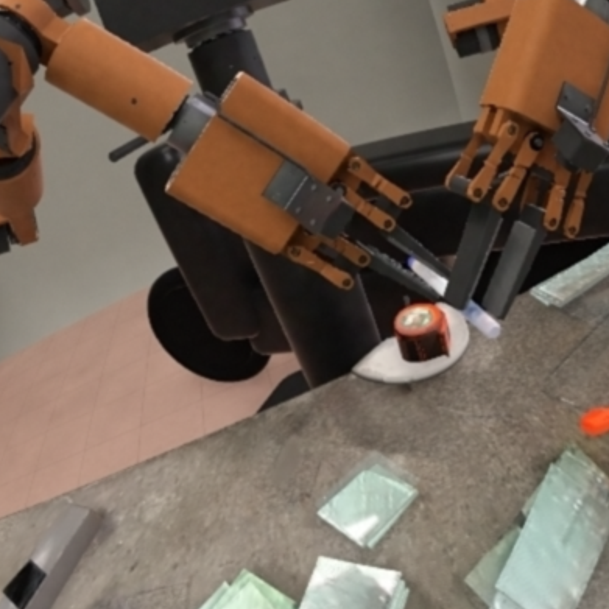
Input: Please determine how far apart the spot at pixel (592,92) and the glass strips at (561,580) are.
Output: 31.5 centimetres
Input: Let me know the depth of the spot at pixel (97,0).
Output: 54.5 centimetres
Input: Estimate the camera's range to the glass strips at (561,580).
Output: 27.6 centimetres
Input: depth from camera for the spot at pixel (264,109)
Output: 28.1 centimetres
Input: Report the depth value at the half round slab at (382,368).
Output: 55.5 centimetres
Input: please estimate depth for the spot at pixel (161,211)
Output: 144.9 centimetres
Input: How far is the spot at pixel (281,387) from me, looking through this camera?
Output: 120.2 centimetres
